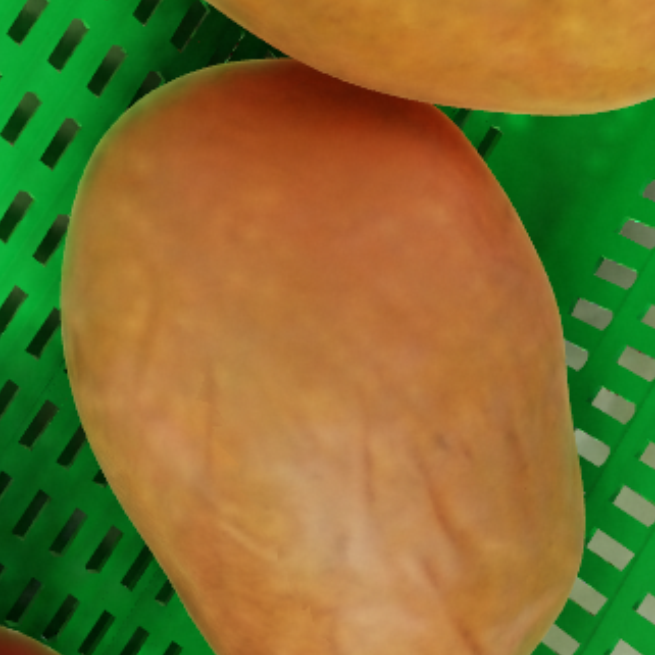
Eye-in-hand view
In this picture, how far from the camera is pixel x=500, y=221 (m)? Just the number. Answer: 0.189
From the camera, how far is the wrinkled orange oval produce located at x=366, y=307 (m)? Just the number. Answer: 0.175
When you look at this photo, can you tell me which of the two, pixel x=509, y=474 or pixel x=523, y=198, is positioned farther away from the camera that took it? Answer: pixel x=523, y=198
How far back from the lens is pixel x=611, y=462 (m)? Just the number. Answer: 0.224
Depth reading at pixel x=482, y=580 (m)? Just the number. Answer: 0.188
